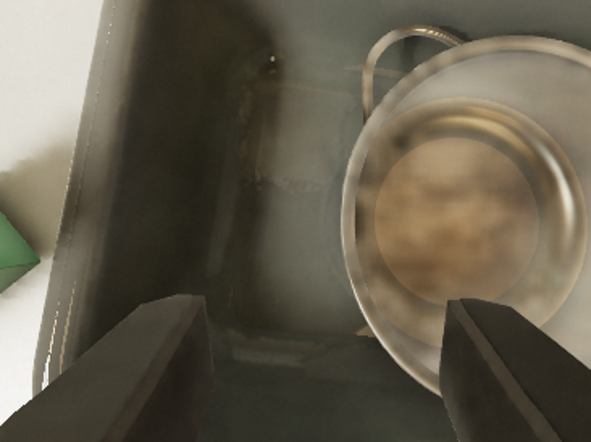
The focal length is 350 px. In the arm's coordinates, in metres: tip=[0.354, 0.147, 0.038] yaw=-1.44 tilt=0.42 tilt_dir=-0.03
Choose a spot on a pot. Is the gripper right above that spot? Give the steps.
Pot: at (522, 187)
Spot straight below the gripper: (313, 276)
Offset right in the image ≈ 0.099 m
Offset up in the image ≈ 0.040 m
Image right, in the arm's axes = (cos(yaw), sin(yaw)) = (cos(-1.44), sin(-1.44)) = (0.130, -0.991)
Image up, in the arm's axes = (-sin(yaw), cos(yaw)) = (0.991, 0.130)
Move = offset right × image right + offset up × image up = 0.099 × (0.130, -0.991) + 0.040 × (0.991, 0.130) = (0.053, -0.093) m
Target = tip + move = (0.354, 0.147) + (0.053, -0.093) = (0.407, 0.054) m
Distance to move = √(0.053² + (-0.093)²) = 0.107 m
Lined up (within 0.02 m)? 0.107 ≥ 0.02, so no
